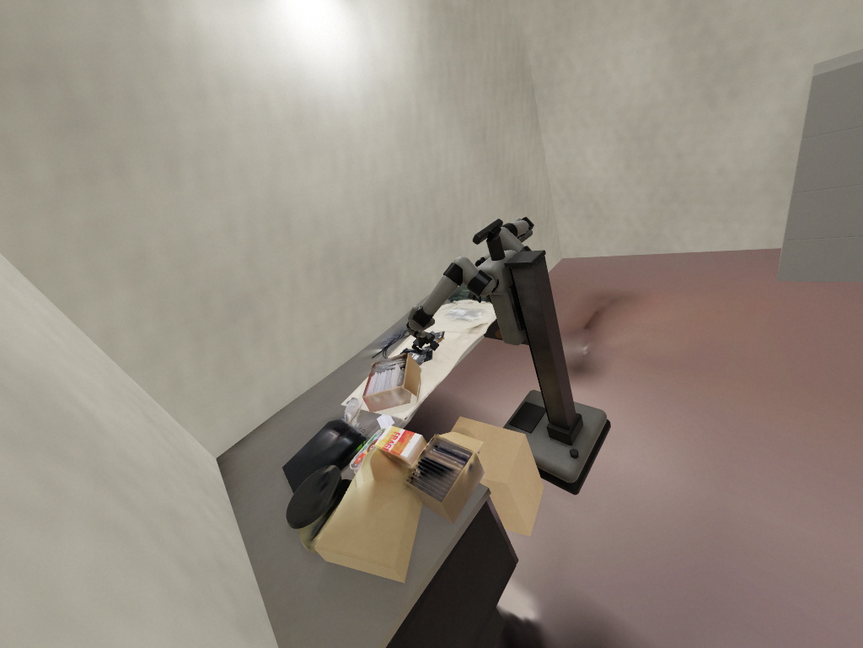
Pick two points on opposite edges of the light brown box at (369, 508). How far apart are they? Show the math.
Physical span ≈ 26.7 cm
Opposite edges: (341, 501), (417, 522)
Span in the image = √((417 − 341)² + (522 − 501)²) = 79 px
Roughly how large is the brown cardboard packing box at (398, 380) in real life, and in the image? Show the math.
Physical span ≈ 28.5 cm
Opposite edges: (364, 389), (419, 375)
Span in the image = √((419 − 364)² + (389 − 375)²) = 57 px
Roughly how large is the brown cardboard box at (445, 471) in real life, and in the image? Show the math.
Physical span ≈ 25.9 cm
Opposite edges: (424, 505), (469, 437)
Span in the image = √((469 − 424)² + (505 − 437)²) = 82 px
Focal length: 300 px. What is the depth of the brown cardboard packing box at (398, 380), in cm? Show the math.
Depth = focal length × physical span ÷ span in the image = 300 × 28.5 ÷ 57 = 150.0 cm
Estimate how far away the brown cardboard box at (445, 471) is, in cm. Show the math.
Depth = focal length × physical span ÷ span in the image = 300 × 25.9 ÷ 82 = 94.8 cm
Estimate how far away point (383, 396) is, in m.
1.450
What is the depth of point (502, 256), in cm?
127.1
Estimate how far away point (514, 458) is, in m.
1.355
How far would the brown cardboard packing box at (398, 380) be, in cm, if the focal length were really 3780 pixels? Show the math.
Depth = focal length × physical span ÷ span in the image = 3780 × 28.5 ÷ 57 = 1890.0 cm
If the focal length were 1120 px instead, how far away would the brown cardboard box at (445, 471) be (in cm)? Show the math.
Depth = focal length × physical span ÷ span in the image = 1120 × 25.9 ÷ 82 = 353.8 cm
